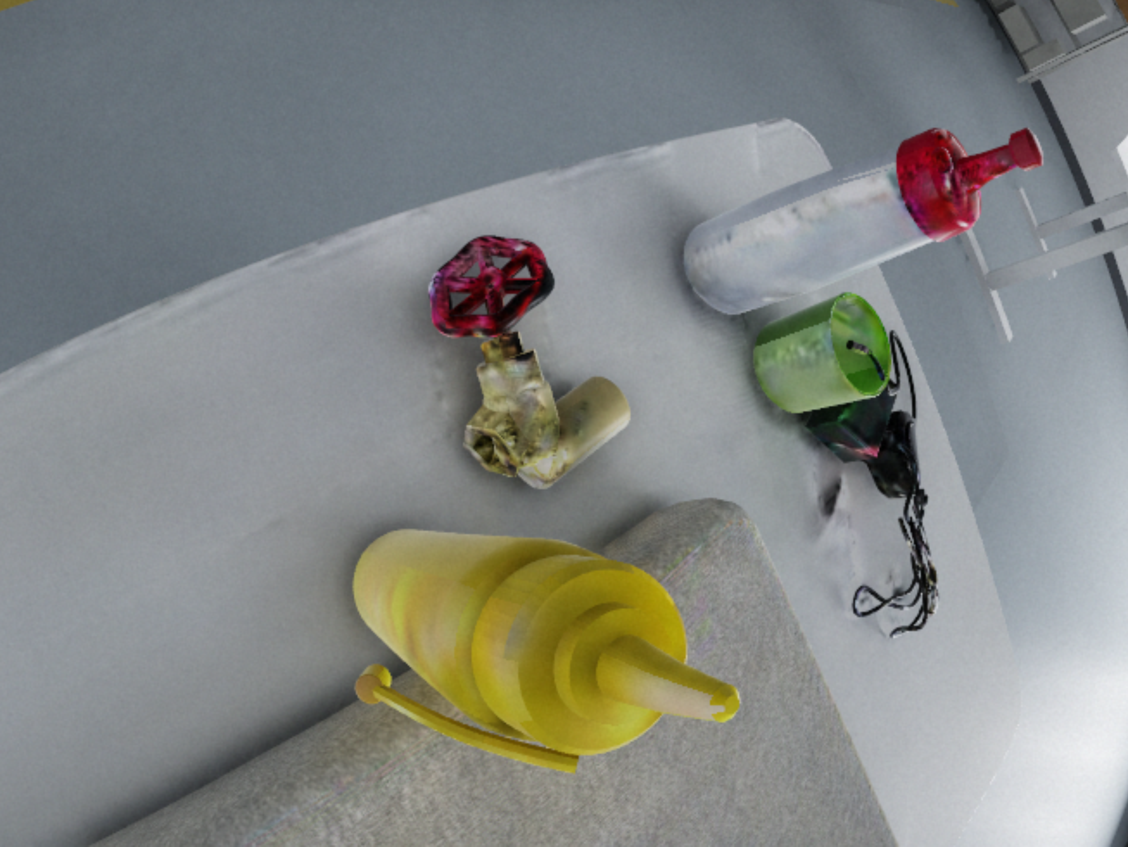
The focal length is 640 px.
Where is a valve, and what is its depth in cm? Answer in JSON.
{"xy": [541, 441], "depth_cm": 24.2}
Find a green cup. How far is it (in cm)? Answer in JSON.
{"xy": [821, 362], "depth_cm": 32.0}
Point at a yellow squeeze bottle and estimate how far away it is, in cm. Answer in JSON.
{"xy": [392, 590], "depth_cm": 15.3}
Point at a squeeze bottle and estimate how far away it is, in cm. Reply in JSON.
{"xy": [766, 253], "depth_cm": 29.8}
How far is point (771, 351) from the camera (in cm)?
34.7
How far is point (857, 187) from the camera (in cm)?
25.7
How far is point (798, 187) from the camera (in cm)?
28.8
